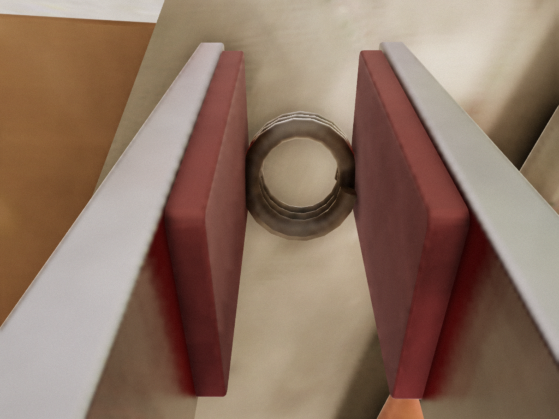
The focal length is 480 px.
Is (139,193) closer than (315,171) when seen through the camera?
Yes

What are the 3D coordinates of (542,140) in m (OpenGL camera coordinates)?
(0.053, 0.014, -0.095)

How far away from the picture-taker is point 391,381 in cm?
4.8

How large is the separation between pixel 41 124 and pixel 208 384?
86mm

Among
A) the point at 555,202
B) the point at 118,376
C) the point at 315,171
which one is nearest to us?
the point at 118,376

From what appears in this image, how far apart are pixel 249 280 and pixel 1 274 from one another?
0.197 feet

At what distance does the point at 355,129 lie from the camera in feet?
0.238

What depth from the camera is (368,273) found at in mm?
62

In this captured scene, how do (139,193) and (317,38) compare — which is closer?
(139,193)

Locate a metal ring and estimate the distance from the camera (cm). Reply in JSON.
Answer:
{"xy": [268, 210], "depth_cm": 7.2}

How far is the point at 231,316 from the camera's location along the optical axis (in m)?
0.053

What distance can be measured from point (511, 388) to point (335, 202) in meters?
0.045

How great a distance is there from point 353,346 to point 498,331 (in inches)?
3.50

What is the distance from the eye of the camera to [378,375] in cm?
11.7

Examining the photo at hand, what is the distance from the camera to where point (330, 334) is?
0.378 ft

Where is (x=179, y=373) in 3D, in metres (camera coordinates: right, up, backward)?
(-0.009, -0.014, -0.041)

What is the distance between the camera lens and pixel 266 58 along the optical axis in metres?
0.104

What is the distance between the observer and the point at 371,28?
10.2 centimetres
